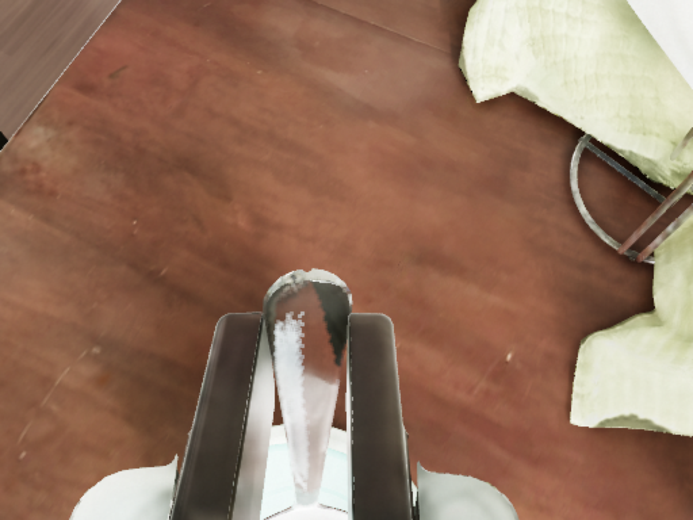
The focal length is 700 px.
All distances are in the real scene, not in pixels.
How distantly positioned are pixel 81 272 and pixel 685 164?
1.273 ft

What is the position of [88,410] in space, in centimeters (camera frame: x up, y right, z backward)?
(-8.6, -14.6, -39.5)

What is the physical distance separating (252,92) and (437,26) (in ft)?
0.47

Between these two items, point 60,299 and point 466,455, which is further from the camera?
point 60,299

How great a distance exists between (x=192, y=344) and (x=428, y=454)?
15.0 centimetres

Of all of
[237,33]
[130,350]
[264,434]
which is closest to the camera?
[264,434]

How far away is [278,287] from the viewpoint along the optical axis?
0.10 metres

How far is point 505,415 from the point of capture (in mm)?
395

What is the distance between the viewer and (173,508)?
3.07 inches

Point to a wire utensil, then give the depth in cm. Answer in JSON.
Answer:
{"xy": [634, 237], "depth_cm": 40.6}

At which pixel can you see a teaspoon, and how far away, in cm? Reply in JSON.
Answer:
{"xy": [310, 355], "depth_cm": 10.9}

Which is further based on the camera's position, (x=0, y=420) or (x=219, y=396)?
(x=0, y=420)

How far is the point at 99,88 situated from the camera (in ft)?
1.58

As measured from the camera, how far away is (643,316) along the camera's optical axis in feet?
1.33

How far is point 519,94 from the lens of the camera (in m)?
0.47

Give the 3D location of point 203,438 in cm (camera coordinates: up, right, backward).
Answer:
(-2.2, -1.7, -8.4)

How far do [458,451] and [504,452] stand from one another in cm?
2.6

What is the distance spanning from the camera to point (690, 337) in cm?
37.6

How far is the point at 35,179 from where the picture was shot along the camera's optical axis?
0.45 m
